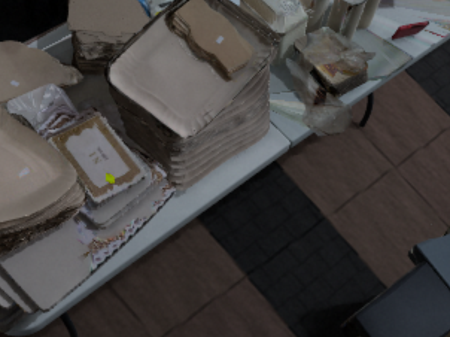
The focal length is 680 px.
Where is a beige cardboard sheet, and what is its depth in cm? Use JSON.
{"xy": [115, 11], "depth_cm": 198.6}
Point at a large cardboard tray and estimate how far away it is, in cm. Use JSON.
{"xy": [169, 66], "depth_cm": 171.2}
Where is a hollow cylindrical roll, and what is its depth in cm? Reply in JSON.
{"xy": [346, 8], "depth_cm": 207.3}
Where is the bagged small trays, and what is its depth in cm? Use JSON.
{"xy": [324, 52], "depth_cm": 205.8}
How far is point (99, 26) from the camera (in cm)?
195.0
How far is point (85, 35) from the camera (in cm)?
193.3
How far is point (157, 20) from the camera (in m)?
1.732
